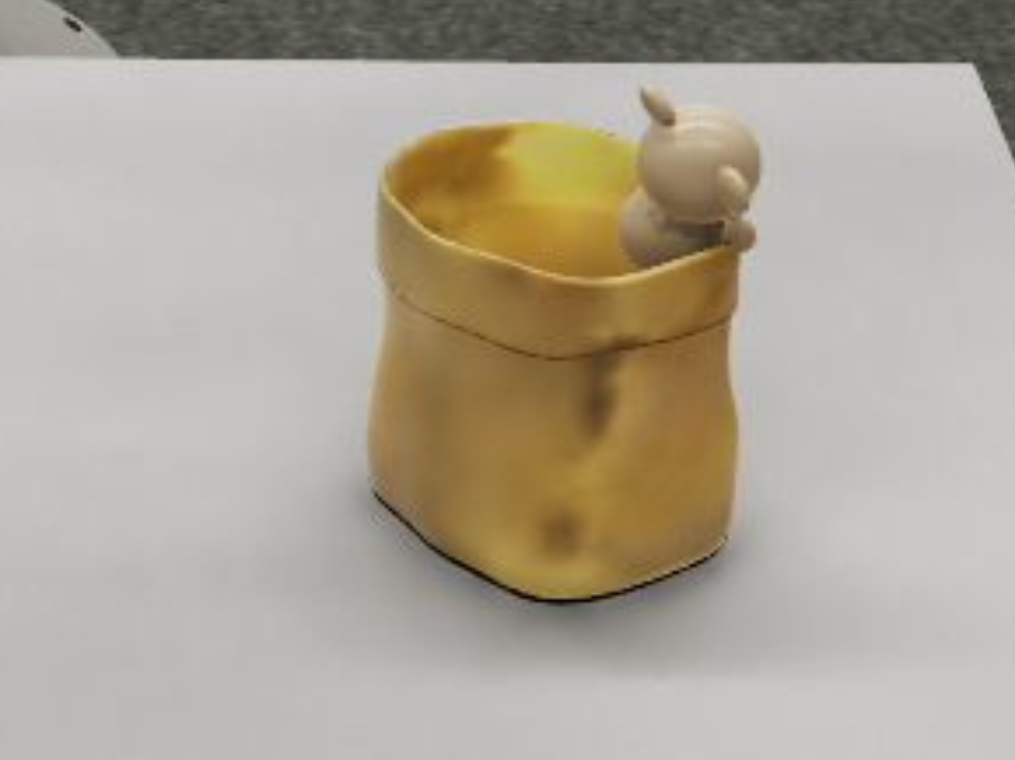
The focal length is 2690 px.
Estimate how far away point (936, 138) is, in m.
0.79
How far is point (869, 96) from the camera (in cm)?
81.7
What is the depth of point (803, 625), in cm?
56.1
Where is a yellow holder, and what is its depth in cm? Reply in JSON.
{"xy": [621, 292], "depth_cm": 54.2}
